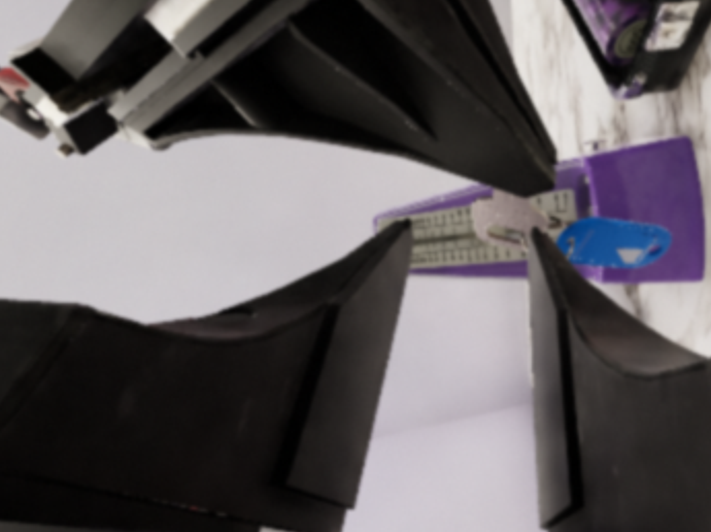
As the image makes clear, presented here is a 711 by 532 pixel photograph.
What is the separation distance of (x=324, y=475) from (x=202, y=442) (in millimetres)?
41

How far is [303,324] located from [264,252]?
70.4cm

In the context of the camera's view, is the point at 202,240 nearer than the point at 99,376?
No

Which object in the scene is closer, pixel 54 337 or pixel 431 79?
pixel 54 337

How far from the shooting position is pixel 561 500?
3.15 inches

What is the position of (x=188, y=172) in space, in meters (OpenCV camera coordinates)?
(-0.204, -0.145, 0.734)

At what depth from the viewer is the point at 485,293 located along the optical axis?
782 millimetres

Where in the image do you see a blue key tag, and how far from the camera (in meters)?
(598, 246), 0.152 meters

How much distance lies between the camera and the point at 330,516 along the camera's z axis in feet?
0.368

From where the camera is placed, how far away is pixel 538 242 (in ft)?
0.403

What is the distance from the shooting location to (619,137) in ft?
1.080

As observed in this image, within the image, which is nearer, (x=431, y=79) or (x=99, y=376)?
(x=99, y=376)

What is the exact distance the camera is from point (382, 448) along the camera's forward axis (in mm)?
881

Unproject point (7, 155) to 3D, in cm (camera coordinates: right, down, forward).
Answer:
(-41.1, -16.1, 74.4)

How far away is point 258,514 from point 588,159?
0.252 meters

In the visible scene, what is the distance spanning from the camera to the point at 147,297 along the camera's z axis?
0.817m

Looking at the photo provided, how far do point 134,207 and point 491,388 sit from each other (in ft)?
2.039

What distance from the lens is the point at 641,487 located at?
4.4 centimetres
